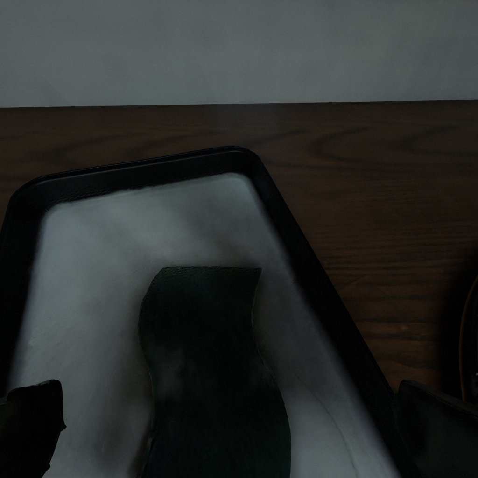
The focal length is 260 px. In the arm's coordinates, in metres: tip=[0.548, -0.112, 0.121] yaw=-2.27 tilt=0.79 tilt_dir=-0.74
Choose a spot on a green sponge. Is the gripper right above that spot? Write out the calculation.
Green sponge: at (228, 383)
Going straight down, the gripper lands at: (230, 409)
Error right in the picture ≈ -0.002 m
Error up in the picture ≈ 0.010 m
Picture right, in the arm's axes = (cos(yaw), sin(yaw)) = (cos(-2.27), sin(-2.27)) = (-0.644, -0.765)
Picture up, in the arm's axes = (-sin(yaw), cos(yaw)) = (0.765, -0.644)
Move = error right * picture right + error up * picture up = -0.002 * (-0.644, -0.765) + 0.010 * (0.765, -0.644) = (0.009, -0.005) m
Goal = tip + move = (0.548, -0.112) + (0.009, -0.005) = (0.557, -0.117) m
Distance to move = sqrt(0.009^2 + (-0.005)^2) = 0.010 m
Lined up (within 0.02 m)? 0.010 < 0.02, so yes
